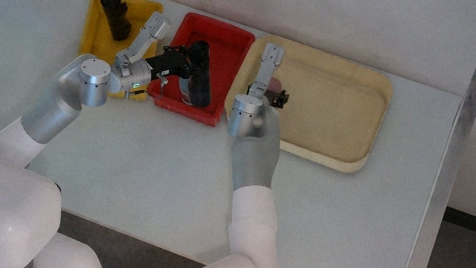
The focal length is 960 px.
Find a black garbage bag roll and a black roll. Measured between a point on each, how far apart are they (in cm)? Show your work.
Black garbage bag roll: at (199, 93), depth ≈ 211.2 cm
Black roll: at (114, 15), depth ≈ 224.2 cm
Gap across the image ≈ 27.9 cm
Depth gap = 224.2 - 211.2 = 13.0 cm
Distance = sqrt(gap across the image^2 + depth gap^2) = sqrt(27.9^2 + 13.0^2) = 30.8 cm
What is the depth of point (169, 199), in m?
2.192
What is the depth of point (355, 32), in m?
2.215
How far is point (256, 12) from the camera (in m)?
2.307
